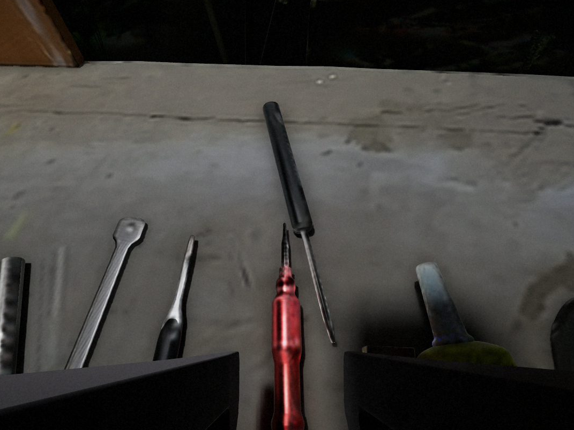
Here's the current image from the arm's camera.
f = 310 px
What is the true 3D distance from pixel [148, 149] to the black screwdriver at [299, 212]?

86 mm

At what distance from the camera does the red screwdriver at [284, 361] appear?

102 mm

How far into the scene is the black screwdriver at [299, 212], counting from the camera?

128 mm

